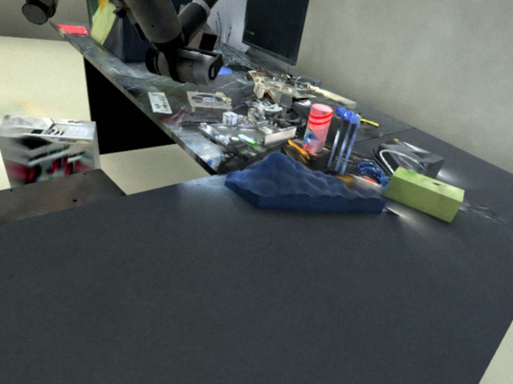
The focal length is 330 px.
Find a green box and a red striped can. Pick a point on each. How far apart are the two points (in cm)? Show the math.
Green box: at (436, 204), depth ≈ 75.5 cm
Red striped can: at (321, 113), depth ≈ 76.7 cm
Offset in the image plane ≈ 34.2 cm
Depth offset = 76.7 - 75.5 = 1.2 cm
Distance = √(offset in the image plane² + depth offset²) = √(34.2² + 1.2²) = 34.2 cm
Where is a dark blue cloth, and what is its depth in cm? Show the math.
Location: (322, 189)
Edge pixels: (225, 178), (361, 184)
Size in pixels = √((361 - 225)² + (184 - 178)²) = 136 px
True size ≈ 29.9 cm
Distance from the camera = focal length × true size / size in pixels = 330 × 29.9 / 136 = 72.6 cm
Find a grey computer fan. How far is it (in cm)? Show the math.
Location: (205, 100)
Edge pixels: (187, 102), (230, 105)
Size in pixels = √((230 - 187)² + (105 - 102)²) = 43 px
True size ≈ 12.9 cm
Distance from the camera = focal length × true size / size in pixels = 330 × 12.9 / 43 = 99.0 cm
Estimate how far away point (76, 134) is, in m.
1.370
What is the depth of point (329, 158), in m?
0.856
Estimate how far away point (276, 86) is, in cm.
115.0
